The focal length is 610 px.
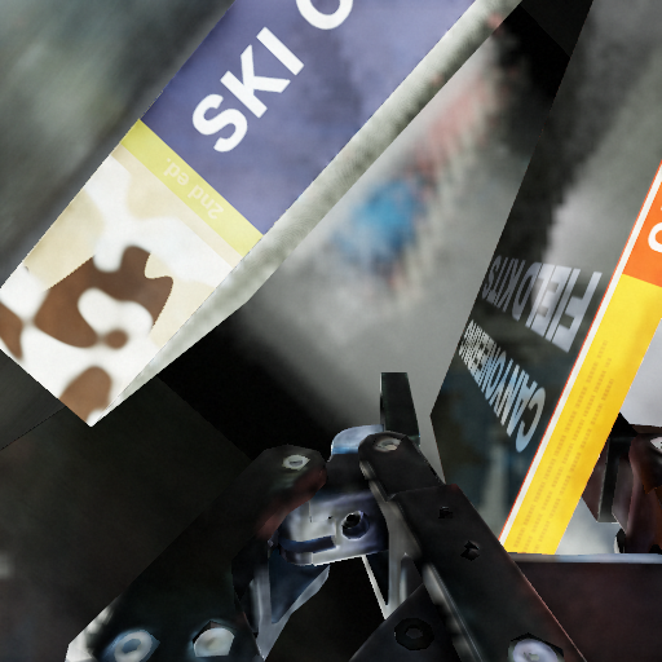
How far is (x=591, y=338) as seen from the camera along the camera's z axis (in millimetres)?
121

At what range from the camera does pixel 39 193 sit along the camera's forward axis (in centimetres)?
10.9

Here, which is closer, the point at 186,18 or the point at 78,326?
the point at 186,18

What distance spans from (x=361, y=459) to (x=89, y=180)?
77 mm

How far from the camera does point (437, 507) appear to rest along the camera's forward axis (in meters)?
0.09

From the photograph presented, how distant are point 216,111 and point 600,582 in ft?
0.34

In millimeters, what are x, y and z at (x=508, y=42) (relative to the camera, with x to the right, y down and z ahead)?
(110, -179, 377)

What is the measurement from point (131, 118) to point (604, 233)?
0.10 meters

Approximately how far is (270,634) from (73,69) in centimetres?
9.6

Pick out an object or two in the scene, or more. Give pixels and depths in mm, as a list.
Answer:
- ski orienteering book [286, 101]: 114 mm

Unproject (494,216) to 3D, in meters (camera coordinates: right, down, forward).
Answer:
(0.107, -0.075, 0.398)

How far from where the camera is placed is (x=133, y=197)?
11.9cm

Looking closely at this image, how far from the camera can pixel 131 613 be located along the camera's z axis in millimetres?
81

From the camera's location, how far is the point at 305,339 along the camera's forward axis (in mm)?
420

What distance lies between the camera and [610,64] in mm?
178

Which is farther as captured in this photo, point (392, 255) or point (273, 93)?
point (392, 255)

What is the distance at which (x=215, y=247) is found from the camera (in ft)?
0.40

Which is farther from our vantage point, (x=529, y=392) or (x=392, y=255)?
(x=392, y=255)
